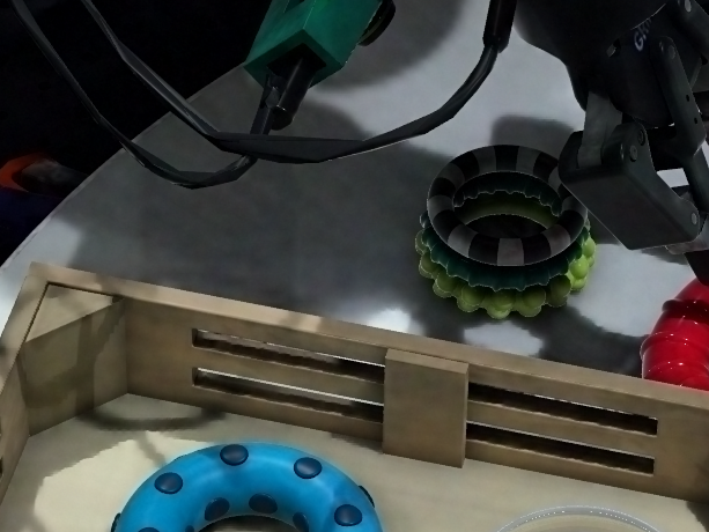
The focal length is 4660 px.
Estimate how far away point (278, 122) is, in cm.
160.7
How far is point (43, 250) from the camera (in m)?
1.787
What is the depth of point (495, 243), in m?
1.747
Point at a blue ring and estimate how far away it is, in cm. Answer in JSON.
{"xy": [325, 522], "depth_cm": 165.6}
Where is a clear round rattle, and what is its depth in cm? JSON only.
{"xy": [580, 529], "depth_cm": 166.1}
